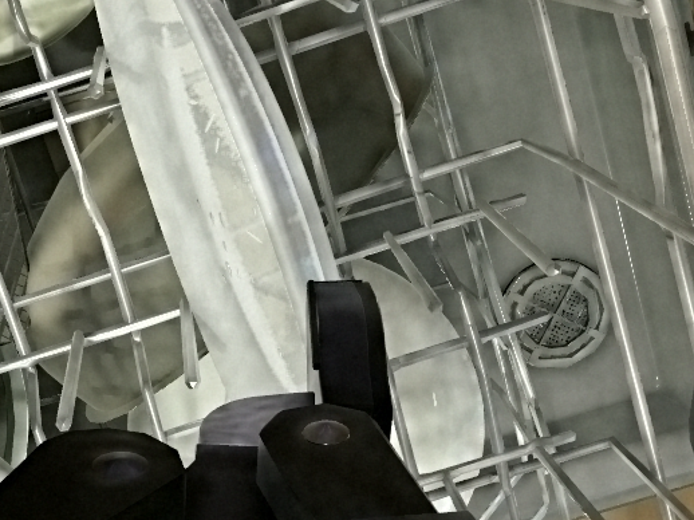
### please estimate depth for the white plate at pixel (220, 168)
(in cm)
About 39.9 cm

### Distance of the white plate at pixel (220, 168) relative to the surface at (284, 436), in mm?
About 279 mm

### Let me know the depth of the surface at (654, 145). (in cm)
About 37.5 cm

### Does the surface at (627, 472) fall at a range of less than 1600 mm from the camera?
Yes

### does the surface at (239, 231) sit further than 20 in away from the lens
No

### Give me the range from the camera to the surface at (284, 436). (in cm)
About 12.5 cm

